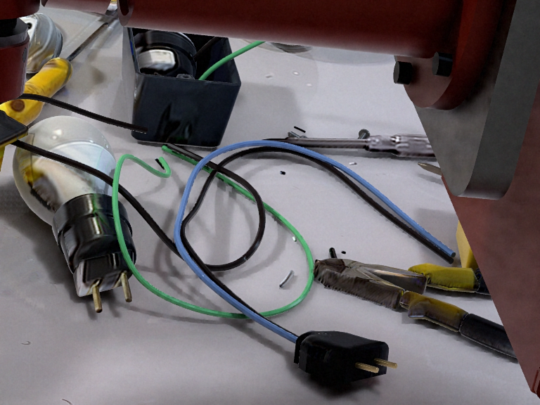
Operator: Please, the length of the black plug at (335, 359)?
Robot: 0.050 metres
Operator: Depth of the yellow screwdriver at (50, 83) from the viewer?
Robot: 1.356 metres
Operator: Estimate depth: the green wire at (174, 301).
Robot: 1.161 metres
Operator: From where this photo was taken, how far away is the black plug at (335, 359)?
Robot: 1.119 metres
